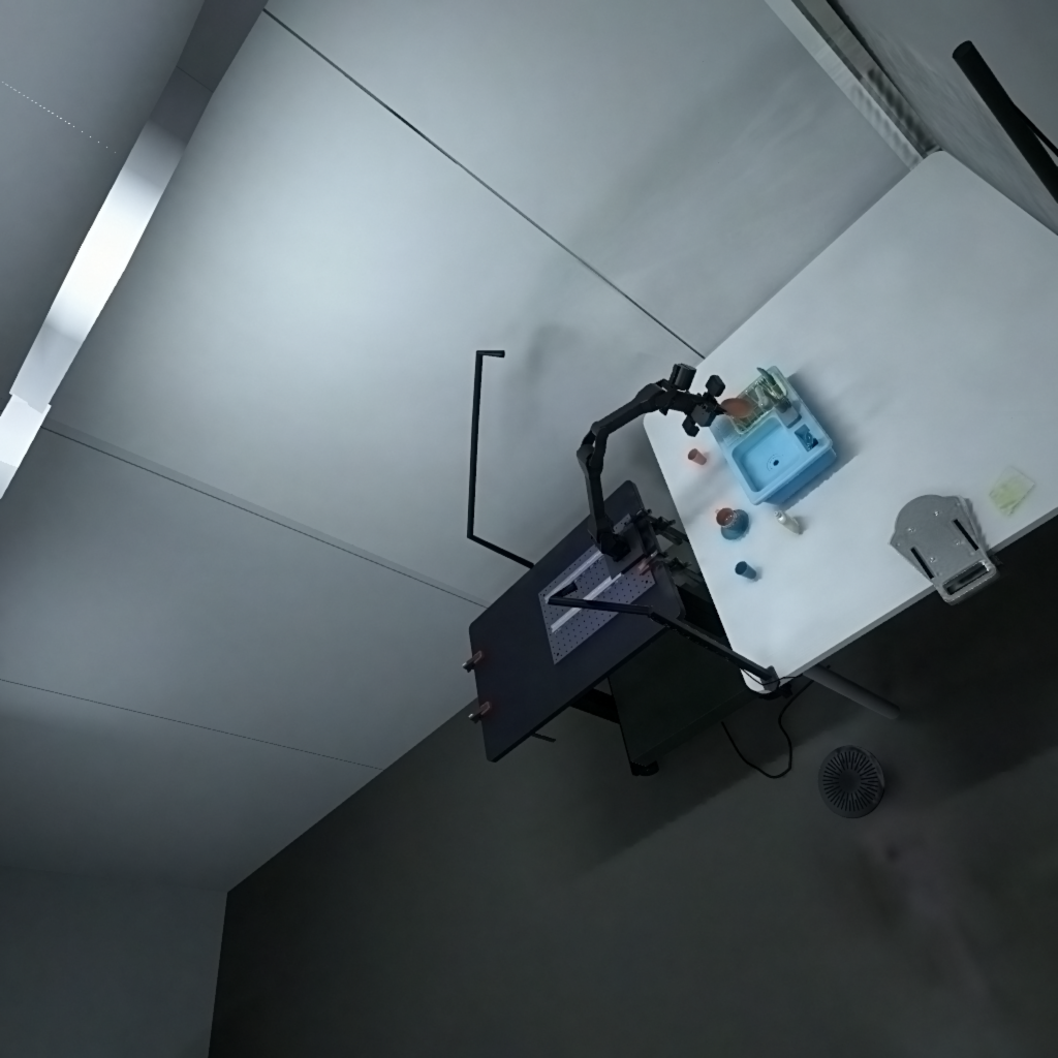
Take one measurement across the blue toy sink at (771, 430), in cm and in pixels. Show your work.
Physical size ≈ 27.0 cm
Endpoints: (728, 463), (805, 405)
Apparent size = √((805 − 728)² + (463 − 405)²) = 96 px
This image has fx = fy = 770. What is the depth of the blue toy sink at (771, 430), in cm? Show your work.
Depth = focal length × physical size ÷ apparent size = 770 × 27.0 ÷ 96 = 216.6 cm
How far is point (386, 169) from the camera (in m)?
2.113
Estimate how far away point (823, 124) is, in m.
2.198
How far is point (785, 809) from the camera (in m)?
2.550
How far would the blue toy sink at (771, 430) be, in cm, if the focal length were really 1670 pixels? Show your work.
Depth = focal length × physical size ÷ apparent size = 1670 × 27.0 ÷ 96 = 469.7 cm
